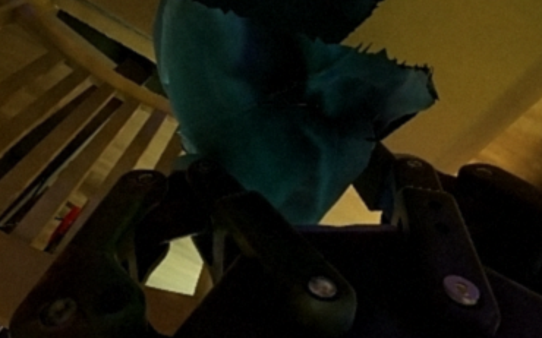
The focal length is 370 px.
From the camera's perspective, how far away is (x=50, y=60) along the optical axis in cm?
47.0

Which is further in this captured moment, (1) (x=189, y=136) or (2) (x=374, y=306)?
(1) (x=189, y=136)

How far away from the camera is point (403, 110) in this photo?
0.385 ft

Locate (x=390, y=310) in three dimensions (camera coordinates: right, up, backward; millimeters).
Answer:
(21, -25, -80)

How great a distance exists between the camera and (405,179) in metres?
0.119

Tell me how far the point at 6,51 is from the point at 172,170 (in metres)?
1.272

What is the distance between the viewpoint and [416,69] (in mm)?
139

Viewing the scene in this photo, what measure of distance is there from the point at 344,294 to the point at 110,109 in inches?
31.23

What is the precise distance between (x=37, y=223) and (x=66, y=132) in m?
0.128

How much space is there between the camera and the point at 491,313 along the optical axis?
0.075m

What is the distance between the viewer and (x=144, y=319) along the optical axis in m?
0.070

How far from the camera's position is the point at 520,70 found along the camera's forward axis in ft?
0.925

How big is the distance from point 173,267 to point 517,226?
1495 mm

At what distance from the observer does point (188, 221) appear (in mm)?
116

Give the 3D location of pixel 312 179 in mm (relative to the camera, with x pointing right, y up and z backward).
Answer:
(12, -2, -130)

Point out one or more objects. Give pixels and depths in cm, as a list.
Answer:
- teal cloth [287, 5]: 21.1 cm
